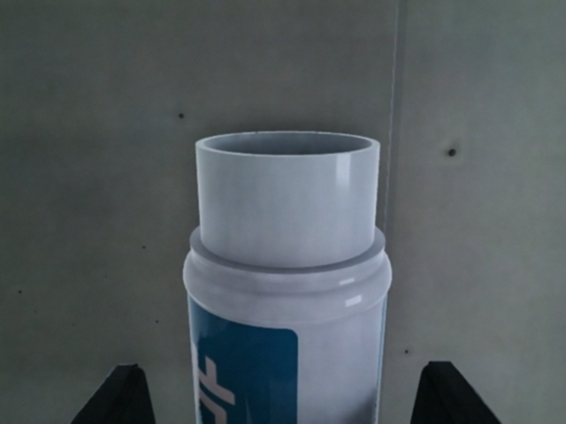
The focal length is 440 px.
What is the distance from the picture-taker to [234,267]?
2.55 inches

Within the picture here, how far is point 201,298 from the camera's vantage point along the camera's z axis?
2.69 inches

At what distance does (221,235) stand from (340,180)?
0.020 m

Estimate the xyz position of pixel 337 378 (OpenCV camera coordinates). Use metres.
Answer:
(0.009, 0.026, 0.069)

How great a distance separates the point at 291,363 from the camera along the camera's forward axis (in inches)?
2.59

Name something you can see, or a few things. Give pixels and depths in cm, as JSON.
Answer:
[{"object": "white bottle", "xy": [256, 254], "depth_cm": 6.5}]

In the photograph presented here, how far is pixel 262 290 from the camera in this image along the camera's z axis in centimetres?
6.4

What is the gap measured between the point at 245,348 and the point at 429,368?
0.126ft

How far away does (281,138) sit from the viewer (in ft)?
0.289

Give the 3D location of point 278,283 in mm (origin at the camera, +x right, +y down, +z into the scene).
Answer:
(-1, 10, 63)

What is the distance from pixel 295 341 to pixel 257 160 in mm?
27

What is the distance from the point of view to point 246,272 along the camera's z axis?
0.209ft

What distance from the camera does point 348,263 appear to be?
0.066 metres

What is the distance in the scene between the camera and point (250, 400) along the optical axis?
69 millimetres

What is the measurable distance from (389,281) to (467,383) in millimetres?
24
